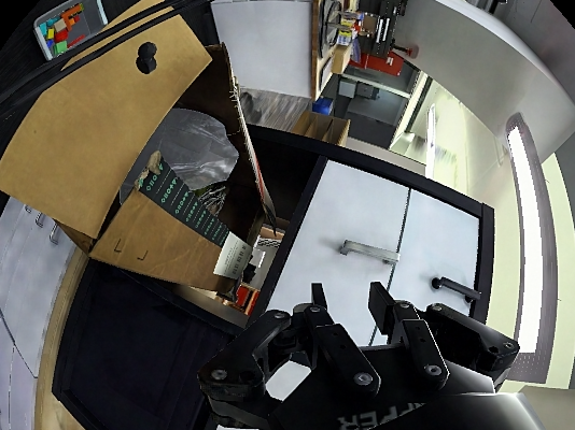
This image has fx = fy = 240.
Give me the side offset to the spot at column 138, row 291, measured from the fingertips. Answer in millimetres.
About 330 millimetres left, I think.

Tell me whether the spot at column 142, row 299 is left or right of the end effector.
Left, no doubt.

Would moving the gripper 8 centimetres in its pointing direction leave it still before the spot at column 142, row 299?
Yes.

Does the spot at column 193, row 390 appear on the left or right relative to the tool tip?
That's left.

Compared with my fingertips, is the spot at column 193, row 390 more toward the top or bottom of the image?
The spot at column 193, row 390 is closer to the bottom edge than the fingertips.

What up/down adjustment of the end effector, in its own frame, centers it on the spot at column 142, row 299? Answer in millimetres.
It's 111 millimetres down in the gripper's frame.

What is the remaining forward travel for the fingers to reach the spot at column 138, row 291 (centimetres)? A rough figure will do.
About 19 centimetres along the axis.

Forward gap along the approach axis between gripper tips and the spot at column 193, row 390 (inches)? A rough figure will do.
Still 4 inches.

